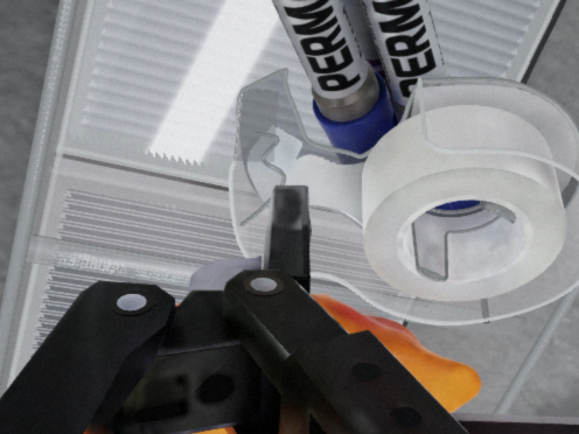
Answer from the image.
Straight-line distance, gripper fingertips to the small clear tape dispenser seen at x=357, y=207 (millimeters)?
Looks like 34 mm.

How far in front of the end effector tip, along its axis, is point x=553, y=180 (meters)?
Still 0.006 m.

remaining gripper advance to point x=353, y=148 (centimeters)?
2.6 cm forward.

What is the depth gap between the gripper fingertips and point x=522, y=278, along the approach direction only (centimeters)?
Estimated 0.9 cm.

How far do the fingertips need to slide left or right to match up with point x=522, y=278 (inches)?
Around 0.7 in right.

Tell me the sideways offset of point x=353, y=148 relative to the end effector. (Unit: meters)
Just about 0.020 m left.

